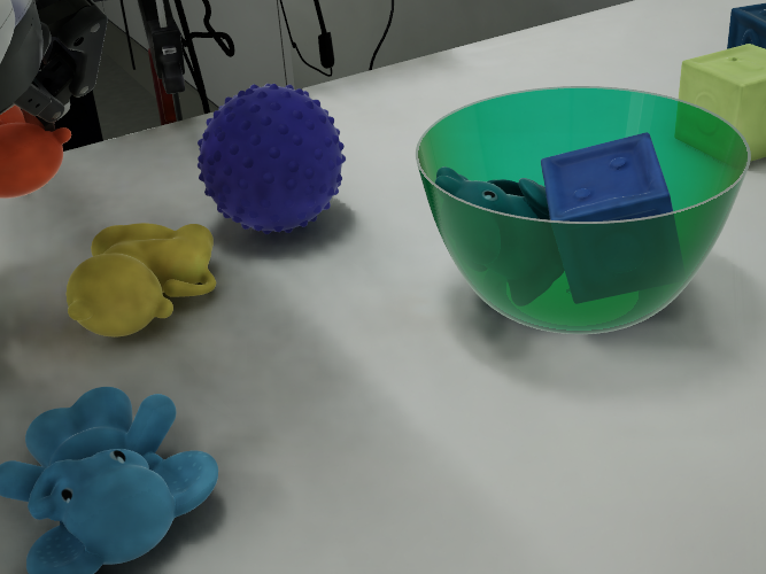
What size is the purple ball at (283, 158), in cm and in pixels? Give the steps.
Real size ≈ 8.3 cm
Edges: (197, 158), (345, 158)
Size in the image = 345 - 197 = 148 px
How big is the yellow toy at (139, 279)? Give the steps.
Real size ≈ 7.9 cm
Edges: (68, 283), (212, 275)
Size in the image = sqrt((212 - 68)^2 + (283 - 275)^2) = 144 px
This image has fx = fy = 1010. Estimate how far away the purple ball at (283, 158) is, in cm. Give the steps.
Distance = focal length * real size / size in the image = 1010 * 8.3 / 148 = 56.6 cm
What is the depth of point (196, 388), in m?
0.47
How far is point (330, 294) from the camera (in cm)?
53.2
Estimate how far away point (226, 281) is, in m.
0.55
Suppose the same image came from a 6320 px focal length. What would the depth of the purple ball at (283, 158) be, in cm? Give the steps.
Distance = focal length * real size / size in the image = 6320 * 8.3 / 148 = 354.4 cm
